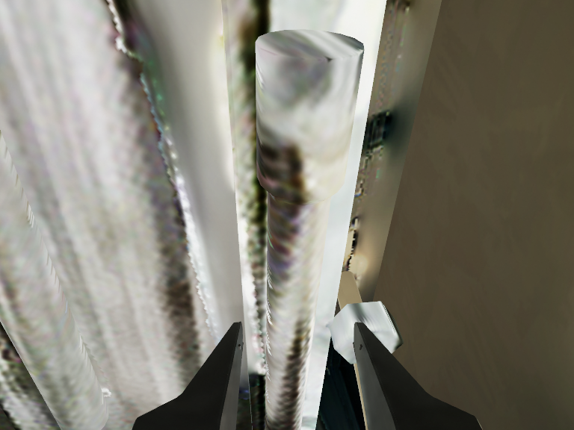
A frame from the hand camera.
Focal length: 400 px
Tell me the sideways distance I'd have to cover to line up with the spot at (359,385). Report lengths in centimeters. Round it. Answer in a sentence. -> The left-right offset of the spot at (359,385) with respect to the end effector is 3 centimeters right.
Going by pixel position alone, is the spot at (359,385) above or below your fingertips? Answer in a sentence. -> The spot at (359,385) appears below the fingertips in the picture.
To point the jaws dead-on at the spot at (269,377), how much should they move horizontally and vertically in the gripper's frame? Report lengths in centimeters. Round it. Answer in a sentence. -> To center the spot at (269,377) on the tool axis, the gripper moves 1 centimeter left and 2 centimeters down.
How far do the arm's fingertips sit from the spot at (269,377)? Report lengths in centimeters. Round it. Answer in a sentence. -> Measured from the fingertips, the spot at (269,377) is 2 centimeters away.
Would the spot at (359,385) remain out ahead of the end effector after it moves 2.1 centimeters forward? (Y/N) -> Y
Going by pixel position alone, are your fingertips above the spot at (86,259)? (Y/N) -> N.
